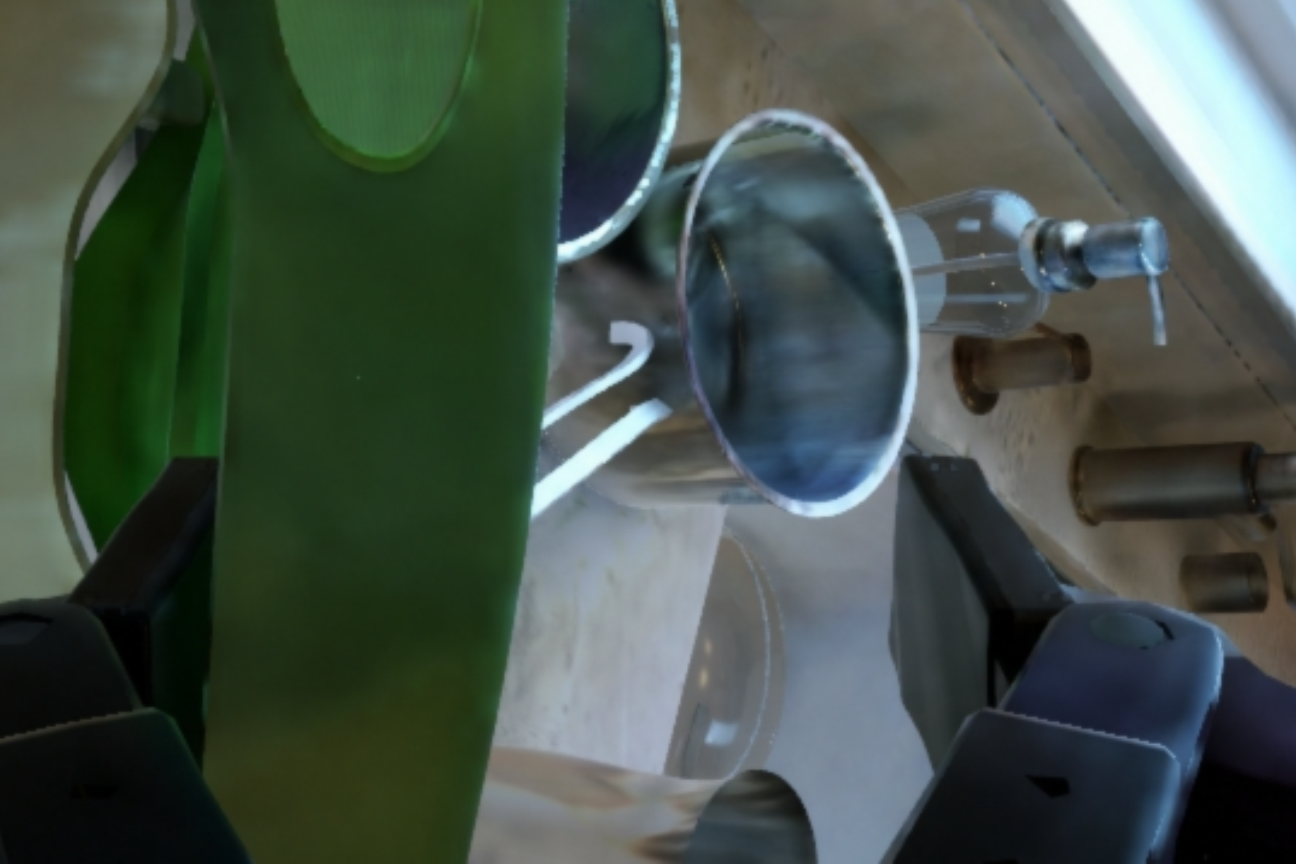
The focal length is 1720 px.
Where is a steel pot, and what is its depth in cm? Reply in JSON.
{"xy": [705, 319], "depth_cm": 83.1}
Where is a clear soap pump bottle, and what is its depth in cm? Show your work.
Location: (1007, 259)
Edge pixels: (989, 186), (1020, 332)
Size in the image = sqrt((1020 - 989)^2 + (332 - 186)^2) = 149 px
Real size ≈ 7.2 cm
Distance from the camera = focal length * real size / size in the image = 1720 * 7.2 / 149 = 83.1 cm
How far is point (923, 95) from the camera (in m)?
0.92
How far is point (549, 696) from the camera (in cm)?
74.2
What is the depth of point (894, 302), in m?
0.79
